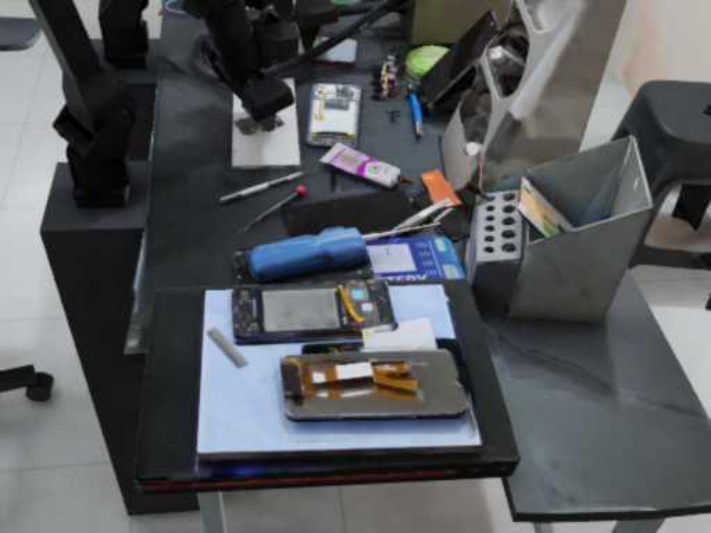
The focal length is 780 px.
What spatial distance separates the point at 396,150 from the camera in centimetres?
112.2

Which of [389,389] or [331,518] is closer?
[389,389]

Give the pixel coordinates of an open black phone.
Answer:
(370,308)

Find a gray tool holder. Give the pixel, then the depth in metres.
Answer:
(608,174), 0.901 metres

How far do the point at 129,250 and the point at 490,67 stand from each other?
0.532 meters

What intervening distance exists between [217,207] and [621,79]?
2114mm

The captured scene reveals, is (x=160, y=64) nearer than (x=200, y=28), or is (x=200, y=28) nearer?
(x=160, y=64)

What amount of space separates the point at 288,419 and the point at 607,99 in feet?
7.343

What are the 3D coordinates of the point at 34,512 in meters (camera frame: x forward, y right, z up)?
(1.475, -0.610, -0.468)

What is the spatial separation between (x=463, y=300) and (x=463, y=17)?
635mm

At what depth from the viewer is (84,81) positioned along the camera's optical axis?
887 millimetres

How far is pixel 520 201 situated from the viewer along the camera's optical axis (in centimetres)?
85.6

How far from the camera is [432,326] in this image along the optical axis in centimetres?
80.8

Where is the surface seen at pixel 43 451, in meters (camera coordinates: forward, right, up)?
(1.568, -0.629, -0.374)

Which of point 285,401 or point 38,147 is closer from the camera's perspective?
point 285,401

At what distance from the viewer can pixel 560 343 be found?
87.8 centimetres

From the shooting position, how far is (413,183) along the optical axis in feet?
3.507

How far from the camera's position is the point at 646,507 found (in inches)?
29.07

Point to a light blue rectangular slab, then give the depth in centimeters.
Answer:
(243,401), 72.8 centimeters

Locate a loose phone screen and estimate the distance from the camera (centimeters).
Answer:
[410, 382], 72.9 centimeters

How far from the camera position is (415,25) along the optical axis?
4.225 ft
